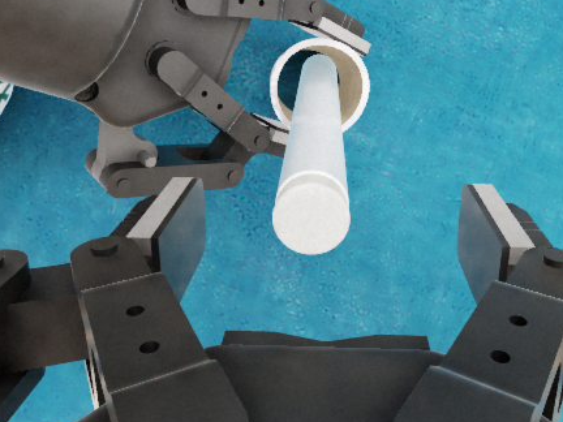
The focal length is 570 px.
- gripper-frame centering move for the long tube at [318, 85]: left: 0.8 cm and up: 1.1 cm
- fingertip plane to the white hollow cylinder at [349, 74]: 15.7 cm
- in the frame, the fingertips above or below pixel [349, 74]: below
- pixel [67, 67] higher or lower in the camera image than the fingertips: higher
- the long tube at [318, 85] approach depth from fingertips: 11.4 cm
